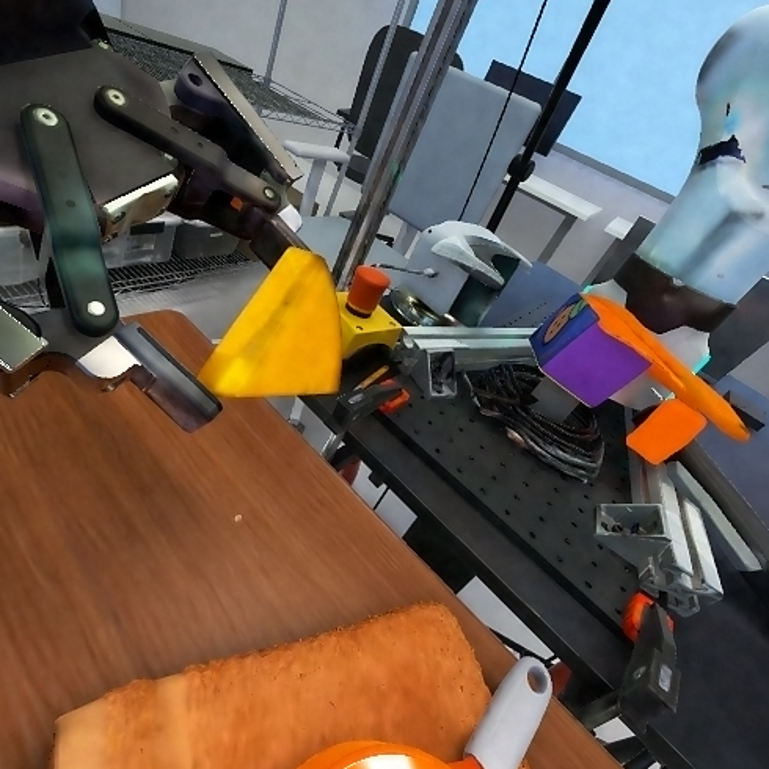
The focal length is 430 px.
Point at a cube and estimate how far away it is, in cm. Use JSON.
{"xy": [606, 366], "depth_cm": 39.8}
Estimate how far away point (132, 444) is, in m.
0.247
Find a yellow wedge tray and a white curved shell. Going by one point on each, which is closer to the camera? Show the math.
Yellow wedge tray: pixel (291, 353), depth: about 15.4 cm
White curved shell: pixel (446, 258), depth: about 52.1 cm
Comparison: 15.4 < 52.1
Answer: yellow wedge tray
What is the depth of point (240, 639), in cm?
19.2
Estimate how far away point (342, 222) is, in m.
1.452
